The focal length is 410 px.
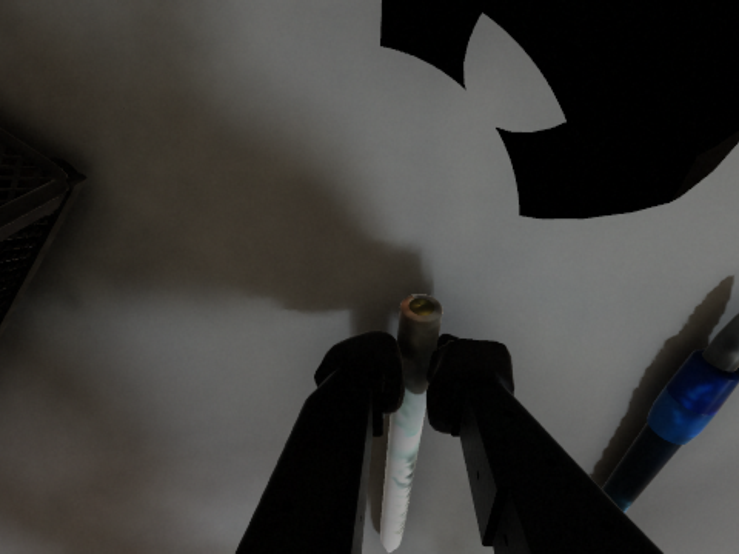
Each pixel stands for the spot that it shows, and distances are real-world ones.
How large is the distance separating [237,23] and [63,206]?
5.0 cm

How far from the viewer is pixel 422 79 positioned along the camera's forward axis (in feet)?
0.25

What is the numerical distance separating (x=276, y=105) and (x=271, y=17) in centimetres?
1.4

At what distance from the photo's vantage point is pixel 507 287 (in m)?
0.10

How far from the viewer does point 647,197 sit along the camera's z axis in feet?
0.05

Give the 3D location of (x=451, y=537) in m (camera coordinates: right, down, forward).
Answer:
(0.033, 0.105, 0.165)

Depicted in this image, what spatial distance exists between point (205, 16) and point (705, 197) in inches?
4.28

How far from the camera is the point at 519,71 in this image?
77 mm

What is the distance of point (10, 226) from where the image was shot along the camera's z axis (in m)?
0.07

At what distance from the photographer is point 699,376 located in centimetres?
10.7

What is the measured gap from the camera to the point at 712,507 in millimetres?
156

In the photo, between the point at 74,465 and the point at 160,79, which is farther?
the point at 74,465

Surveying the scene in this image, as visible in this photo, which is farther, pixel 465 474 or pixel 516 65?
pixel 465 474

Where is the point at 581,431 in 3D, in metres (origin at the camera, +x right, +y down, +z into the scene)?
(0.068, 0.050, 0.132)

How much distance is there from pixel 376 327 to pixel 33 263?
0.262 ft

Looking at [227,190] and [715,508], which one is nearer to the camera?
[227,190]

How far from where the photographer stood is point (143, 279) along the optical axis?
9.9cm

